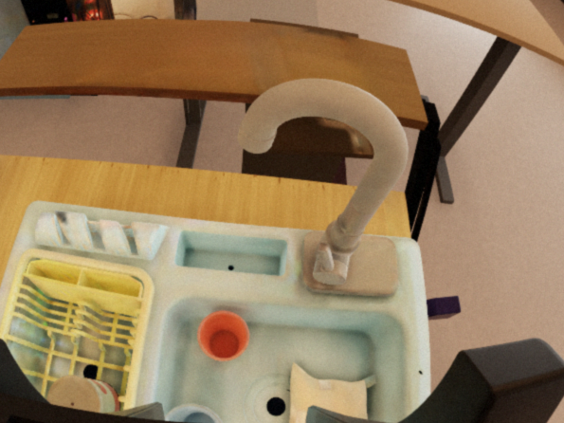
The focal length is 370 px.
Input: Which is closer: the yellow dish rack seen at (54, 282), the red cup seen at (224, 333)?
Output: The yellow dish rack.
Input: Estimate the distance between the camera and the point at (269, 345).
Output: The point at (269, 345) sits about 13.3 inches away.
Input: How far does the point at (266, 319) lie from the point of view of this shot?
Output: It's 13.1 inches away.
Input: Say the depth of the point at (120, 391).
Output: About 11.2 inches.
